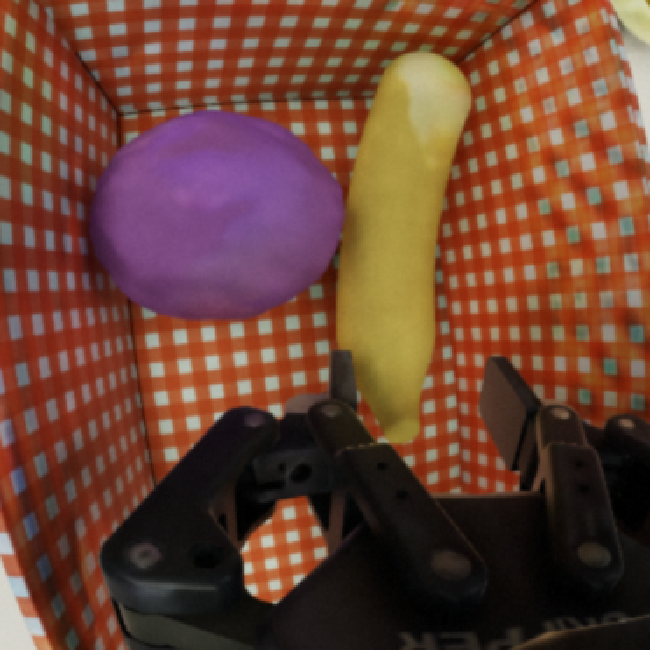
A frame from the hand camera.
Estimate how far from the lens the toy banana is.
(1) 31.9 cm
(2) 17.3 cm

2

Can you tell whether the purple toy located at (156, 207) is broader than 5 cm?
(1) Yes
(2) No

1

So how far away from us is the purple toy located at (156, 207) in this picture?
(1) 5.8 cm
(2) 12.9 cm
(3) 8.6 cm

2

